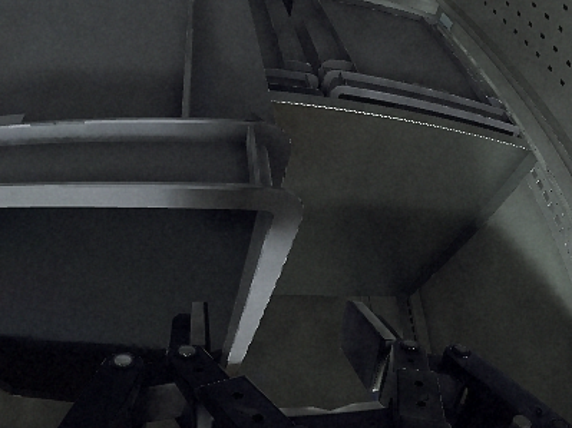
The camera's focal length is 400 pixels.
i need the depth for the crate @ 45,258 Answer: 214 mm
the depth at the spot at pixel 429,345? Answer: 966 mm
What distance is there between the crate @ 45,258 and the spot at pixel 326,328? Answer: 878 mm
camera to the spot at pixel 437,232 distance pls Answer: 838 mm
